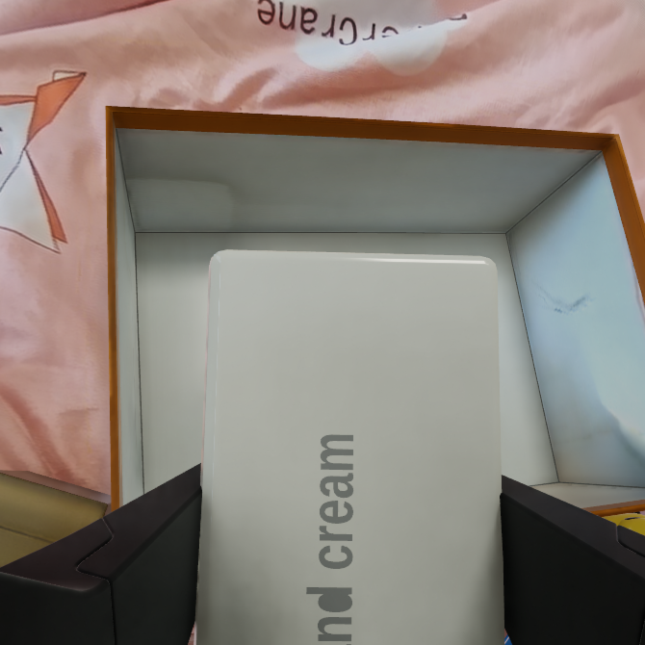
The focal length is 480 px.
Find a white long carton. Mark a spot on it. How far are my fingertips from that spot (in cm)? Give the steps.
Where the fingertips would meet: pixel (331, 486), depth ≈ 10.8 cm
White long carton: pixel (346, 616), depth ≈ 8.4 cm
Ahead = object depth − fingertip depth = 8.4 − 10.8 = -2.4 cm
Right of the fingertips ≈ 0.1 cm
Down from the fingertips ≈ 1.6 cm
Straight-line distance = √(ahead² + right² + down²) = √((-2.4)² + 0.1² + 1.6²) = 2.9 cm
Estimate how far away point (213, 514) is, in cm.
8.5
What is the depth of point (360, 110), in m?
0.38
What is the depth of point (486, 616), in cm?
8.4
